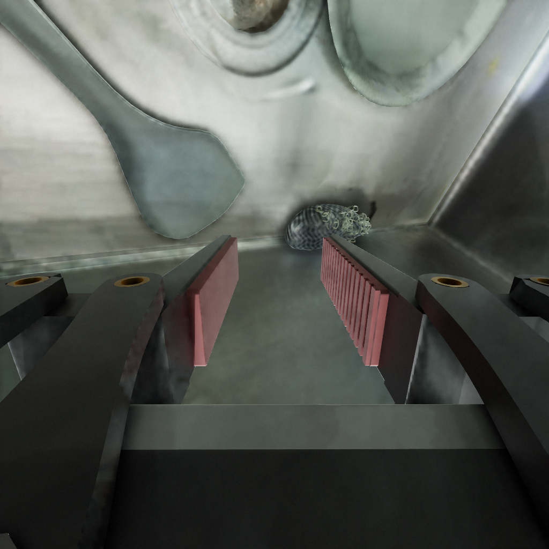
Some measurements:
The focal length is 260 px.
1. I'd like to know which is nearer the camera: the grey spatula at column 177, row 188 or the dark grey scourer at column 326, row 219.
grey spatula
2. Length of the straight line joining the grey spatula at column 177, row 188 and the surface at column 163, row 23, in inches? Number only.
4.0
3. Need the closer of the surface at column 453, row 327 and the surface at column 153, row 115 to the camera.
surface at column 453, row 327
